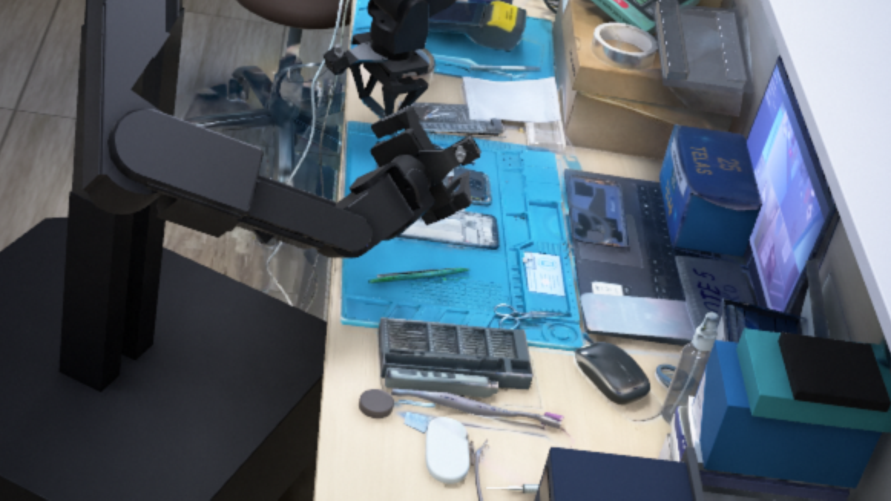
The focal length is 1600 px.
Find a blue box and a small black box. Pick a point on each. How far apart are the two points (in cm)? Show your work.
Blue box: at (723, 435), depth ≈ 166.5 cm
Small black box: at (854, 362), depth ≈ 166.5 cm
Difference in the image plane ≈ 15.7 cm
Depth difference = 166.5 - 166.5 = 0.0 cm
Total distance = √(difference in the image plane² + depth difference²) = √(15.7² + 0.0²) = 15.7 cm
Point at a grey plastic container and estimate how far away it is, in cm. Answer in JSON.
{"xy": [710, 32], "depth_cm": 238.0}
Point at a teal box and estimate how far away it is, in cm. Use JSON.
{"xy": [758, 374], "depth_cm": 164.2}
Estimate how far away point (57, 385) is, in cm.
250.1
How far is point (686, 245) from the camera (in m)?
2.181
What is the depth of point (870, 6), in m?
1.684
